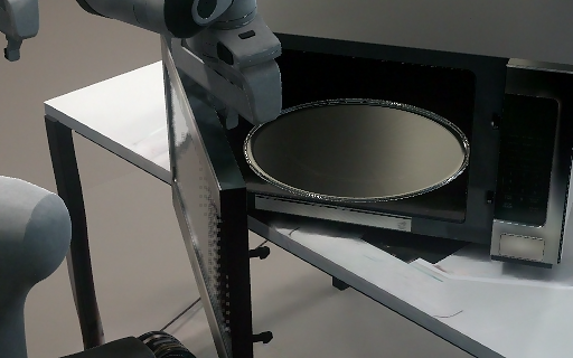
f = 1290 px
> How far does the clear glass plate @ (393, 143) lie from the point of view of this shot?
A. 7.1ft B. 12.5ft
A.
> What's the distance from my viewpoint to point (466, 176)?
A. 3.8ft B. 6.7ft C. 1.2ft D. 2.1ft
B.
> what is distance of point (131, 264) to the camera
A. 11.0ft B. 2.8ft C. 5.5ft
A.
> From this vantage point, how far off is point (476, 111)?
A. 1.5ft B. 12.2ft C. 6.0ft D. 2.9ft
C.
